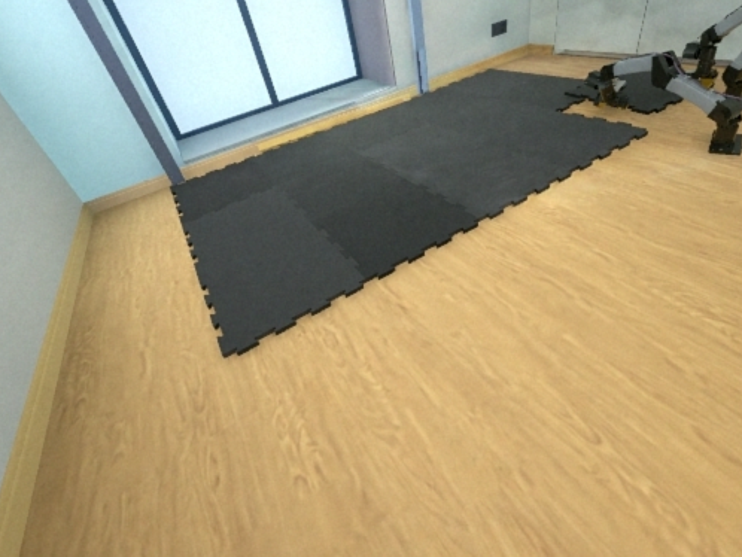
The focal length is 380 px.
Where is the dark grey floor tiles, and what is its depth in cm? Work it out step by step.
Pixel: (322, 255)
Edge pixels: (210, 318), (344, 256)
Apparent size = sqrt((344 - 210)^2 + (318 - 256)^2) = 148 px
Physical size ≈ 48.0 cm
Distance from the camera = focal length * physical size / apparent size = 380 * 48.0 / 148 = 123.2 cm
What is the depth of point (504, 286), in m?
1.095
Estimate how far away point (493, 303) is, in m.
1.054
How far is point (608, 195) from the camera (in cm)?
134.2
